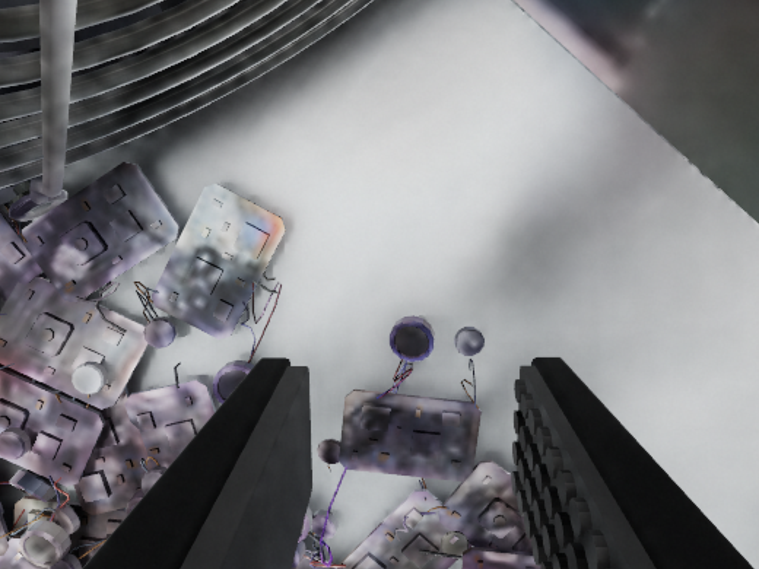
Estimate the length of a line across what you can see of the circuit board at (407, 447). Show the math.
True span ≈ 2.5 cm
Edge pixels: (341, 436), (474, 459)
Span in pixels = √((474 − 341)² + (459 − 436)²) = 135 px
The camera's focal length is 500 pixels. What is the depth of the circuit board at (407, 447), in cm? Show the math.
Distance from the camera = focal length × true span / span in pixels = 500 × 2.5 / 135 = 9.3 cm
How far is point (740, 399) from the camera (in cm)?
9.2
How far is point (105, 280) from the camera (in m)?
0.09
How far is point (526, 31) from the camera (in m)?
0.08
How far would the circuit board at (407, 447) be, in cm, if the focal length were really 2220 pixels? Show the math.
Distance from the camera = focal length × true span / span in pixels = 2220 × 2.5 / 135 = 41.1 cm
